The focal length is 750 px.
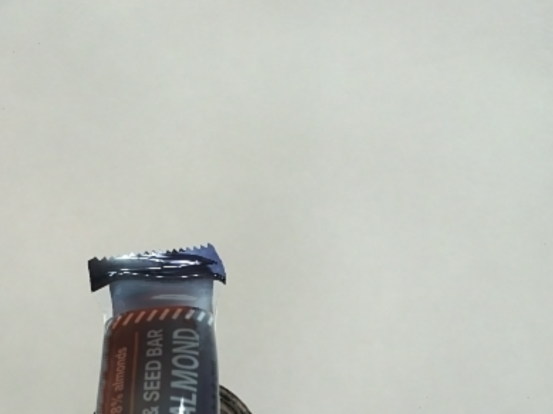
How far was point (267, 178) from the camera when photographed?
1.555ft

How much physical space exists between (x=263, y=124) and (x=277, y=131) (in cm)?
1.2

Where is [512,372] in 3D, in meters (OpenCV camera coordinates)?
(0.115, 0.082, 0.383)

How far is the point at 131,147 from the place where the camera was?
0.483 metres

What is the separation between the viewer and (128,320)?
22.0 cm

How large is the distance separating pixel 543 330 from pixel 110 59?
353 mm

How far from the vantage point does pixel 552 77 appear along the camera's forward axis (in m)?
0.599

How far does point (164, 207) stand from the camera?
0.444 metres

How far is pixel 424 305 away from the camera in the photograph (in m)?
0.409

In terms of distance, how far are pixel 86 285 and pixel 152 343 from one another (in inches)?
7.50

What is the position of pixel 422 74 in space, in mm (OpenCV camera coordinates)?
(108, -99, 585)

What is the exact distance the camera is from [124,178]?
459mm

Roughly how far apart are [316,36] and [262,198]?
0.677 ft

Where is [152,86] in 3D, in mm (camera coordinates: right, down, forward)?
(-90, -88, 538)

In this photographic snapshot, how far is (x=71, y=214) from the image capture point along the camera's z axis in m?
0.430

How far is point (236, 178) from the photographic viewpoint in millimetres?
471

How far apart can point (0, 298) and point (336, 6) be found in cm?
40.3

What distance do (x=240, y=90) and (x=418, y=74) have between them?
0.138 meters
